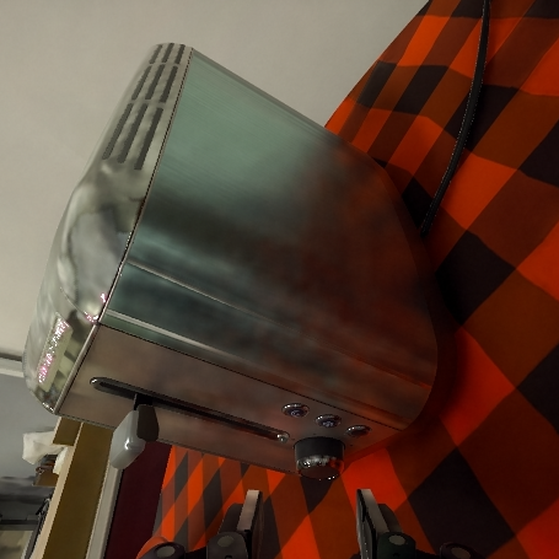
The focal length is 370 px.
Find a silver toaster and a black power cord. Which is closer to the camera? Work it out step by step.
Silver toaster: pixel (308, 261), depth ≈ 15.8 cm
Black power cord: pixel (477, 86), depth ≈ 24.0 cm
Depths: 15.8 < 24.0
Closer to the camera: silver toaster
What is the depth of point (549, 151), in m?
0.19
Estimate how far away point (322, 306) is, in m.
0.15
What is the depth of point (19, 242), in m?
0.64
